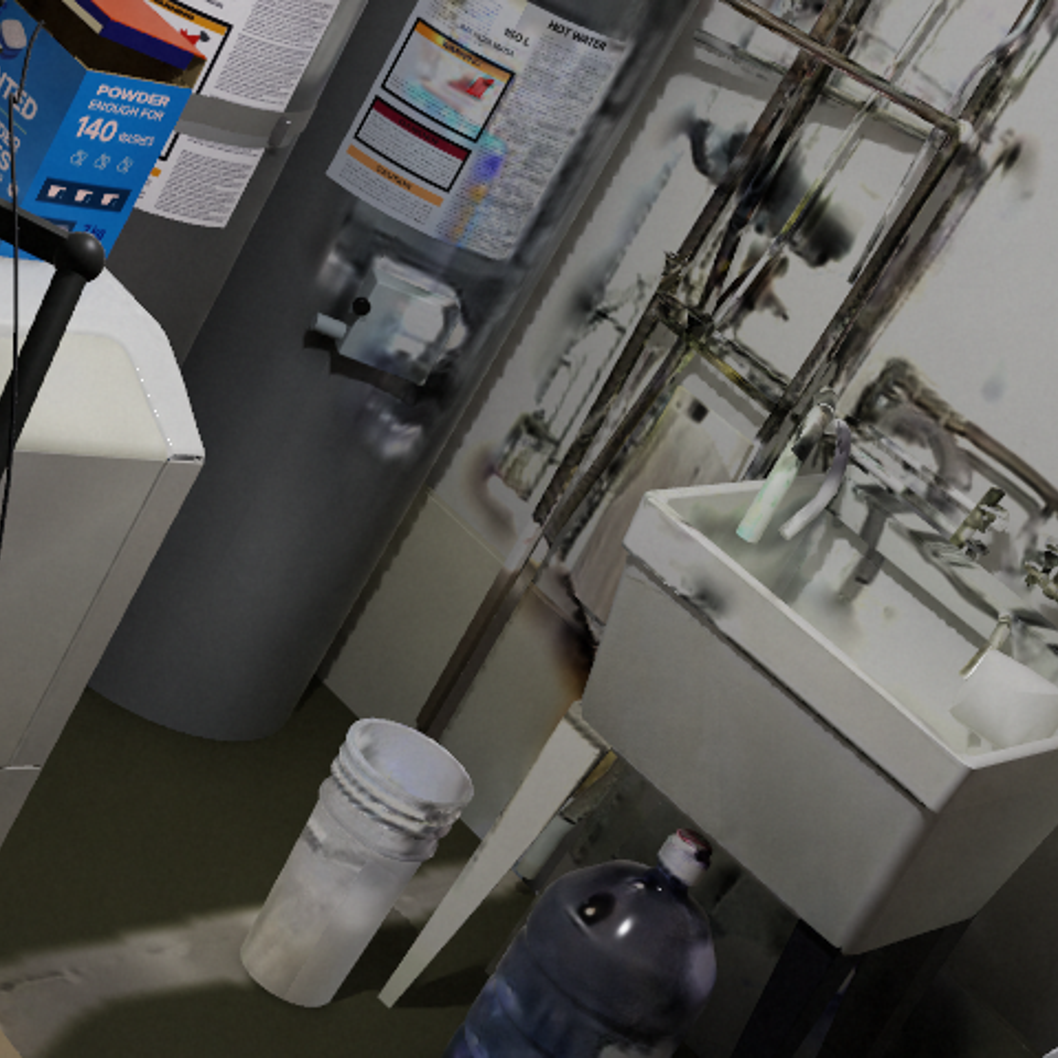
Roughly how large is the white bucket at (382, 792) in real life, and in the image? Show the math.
True size ≈ 40.2 cm
Edge pixels: (287, 1000), (425, 735)
Apparent size = √((425 − 287)² + (1000 − 735)²) = 299 px
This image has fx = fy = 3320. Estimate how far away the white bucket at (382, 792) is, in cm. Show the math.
Distance from the camera = focal length × true size / apparent size = 3320 × 40.2 / 299 = 446.4 cm
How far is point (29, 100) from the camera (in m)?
3.689
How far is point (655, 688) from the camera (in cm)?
426.1
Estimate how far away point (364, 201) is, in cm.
461.3
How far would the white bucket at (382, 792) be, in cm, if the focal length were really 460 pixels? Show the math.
Distance from the camera = focal length × true size / apparent size = 460 × 40.2 / 299 = 61.8 cm
